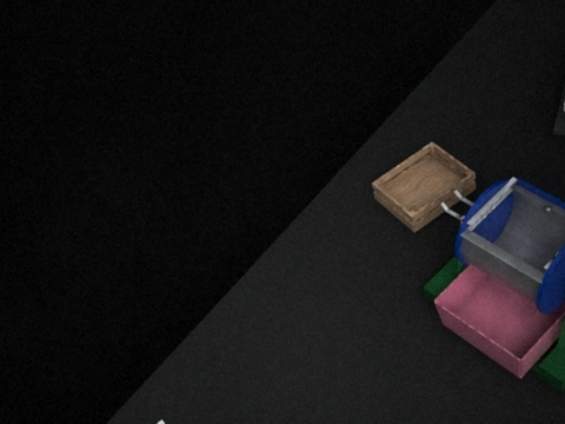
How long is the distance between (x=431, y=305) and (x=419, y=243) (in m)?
0.10

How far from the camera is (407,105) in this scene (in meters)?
1.17

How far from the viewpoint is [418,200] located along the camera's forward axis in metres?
1.03

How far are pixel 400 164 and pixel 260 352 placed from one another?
0.34m

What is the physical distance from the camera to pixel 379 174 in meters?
1.09

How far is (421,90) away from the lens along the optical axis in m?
1.19

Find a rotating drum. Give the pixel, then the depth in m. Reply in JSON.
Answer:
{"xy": [513, 233], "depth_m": 0.869}

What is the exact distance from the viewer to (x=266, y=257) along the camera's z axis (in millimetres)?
1041

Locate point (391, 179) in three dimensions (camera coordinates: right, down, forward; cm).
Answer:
(15.8, -4.7, 105.8)

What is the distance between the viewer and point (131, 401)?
94.0 centimetres

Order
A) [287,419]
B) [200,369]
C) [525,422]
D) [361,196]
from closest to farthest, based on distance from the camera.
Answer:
[525,422], [287,419], [200,369], [361,196]

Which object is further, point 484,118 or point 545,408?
point 484,118

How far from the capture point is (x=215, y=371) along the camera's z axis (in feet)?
3.08

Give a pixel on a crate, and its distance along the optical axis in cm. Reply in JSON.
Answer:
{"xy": [413, 204], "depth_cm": 103.3}

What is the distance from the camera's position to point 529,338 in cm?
86.4

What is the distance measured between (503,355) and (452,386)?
2.90 inches

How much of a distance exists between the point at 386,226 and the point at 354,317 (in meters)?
0.15

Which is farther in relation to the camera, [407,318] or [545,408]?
[407,318]

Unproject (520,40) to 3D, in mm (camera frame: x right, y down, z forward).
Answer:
(393, -282, 1210)
